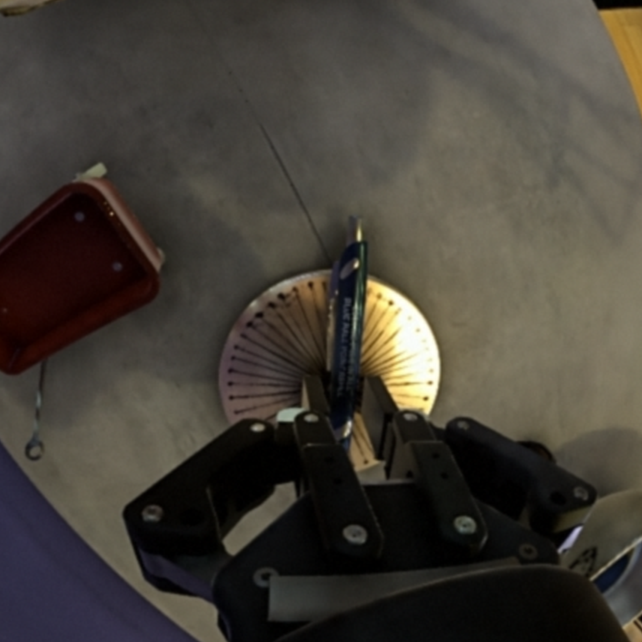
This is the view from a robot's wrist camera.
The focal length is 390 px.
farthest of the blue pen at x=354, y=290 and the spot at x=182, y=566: blue pen at x=354, y=290
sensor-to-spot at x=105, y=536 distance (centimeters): 19.6
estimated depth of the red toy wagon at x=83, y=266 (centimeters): 12.7
